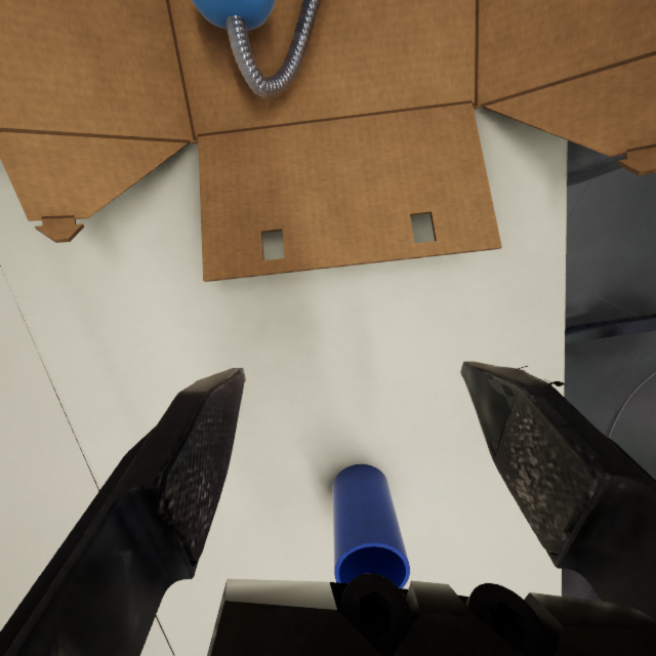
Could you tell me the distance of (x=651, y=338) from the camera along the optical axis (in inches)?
41.21

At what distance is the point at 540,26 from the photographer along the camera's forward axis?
172 mm

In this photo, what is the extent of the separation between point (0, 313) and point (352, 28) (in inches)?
12.49

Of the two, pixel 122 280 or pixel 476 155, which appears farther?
pixel 122 280

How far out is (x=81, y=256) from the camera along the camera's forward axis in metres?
0.22

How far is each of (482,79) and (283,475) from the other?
0.33 m

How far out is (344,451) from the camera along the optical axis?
0.865ft

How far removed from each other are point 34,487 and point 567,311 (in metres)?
1.31

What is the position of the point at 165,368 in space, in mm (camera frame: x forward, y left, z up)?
(244, 130, -32)

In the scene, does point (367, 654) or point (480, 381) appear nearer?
point (367, 654)

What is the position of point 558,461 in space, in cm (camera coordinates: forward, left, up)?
(6.1, -4.6, -2.7)

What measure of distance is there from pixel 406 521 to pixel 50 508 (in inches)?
12.80

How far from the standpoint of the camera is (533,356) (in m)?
0.24

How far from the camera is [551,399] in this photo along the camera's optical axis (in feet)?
0.23

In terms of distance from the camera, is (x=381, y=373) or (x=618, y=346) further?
(x=618, y=346)

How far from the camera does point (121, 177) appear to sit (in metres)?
0.18

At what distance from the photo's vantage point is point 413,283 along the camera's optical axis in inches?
8.96
